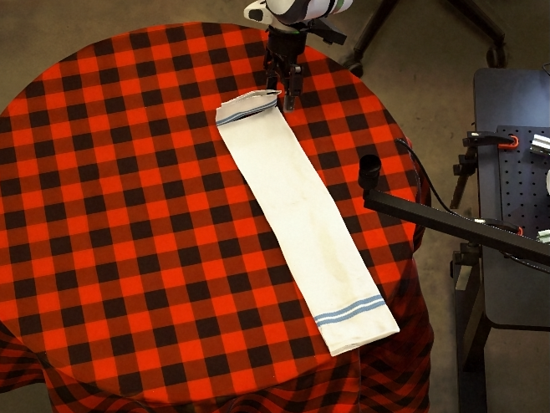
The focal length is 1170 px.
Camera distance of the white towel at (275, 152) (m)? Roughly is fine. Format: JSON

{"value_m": 2.4}

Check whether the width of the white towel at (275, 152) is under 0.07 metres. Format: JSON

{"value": false}

